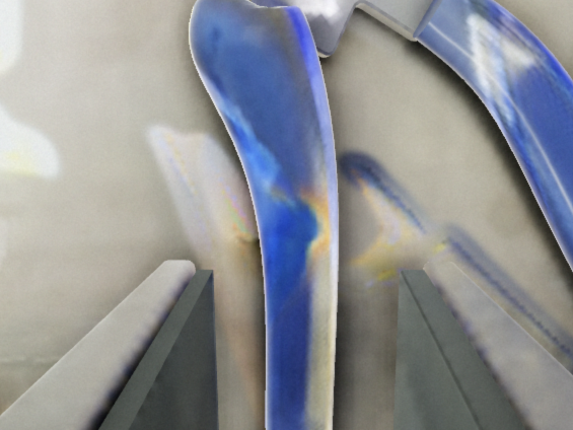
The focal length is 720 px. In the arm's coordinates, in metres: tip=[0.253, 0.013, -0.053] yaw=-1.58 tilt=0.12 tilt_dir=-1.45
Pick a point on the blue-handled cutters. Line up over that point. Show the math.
Blue-handled cutters: at (283, 120)
Spot straight below the gripper: (302, 350)
Error right in the picture ≈ -0.003 m
Error up in the picture ≈ 0.032 m
Picture right, in the arm's axes = (cos(yaw), sin(yaw)) = (cos(-1.58), sin(-1.58)) = (-0.009, -1.000)
Picture up, in the arm's axes = (-sin(yaw), cos(yaw)) = (1.000, -0.009)
Move = error right × picture right + error up × picture up = -0.003 × (-0.009, -1.000) + 0.032 × (1.000, -0.009) = (0.032, 0.003) m
Goal = tip + move = (0.253, 0.013) + (0.032, 0.003) = (0.285, 0.016) m
Distance to move = √(0.032² + 0.003²) = 0.032 m
Lined up already (within 0.02 m)? 0.032 ≥ 0.02, so no
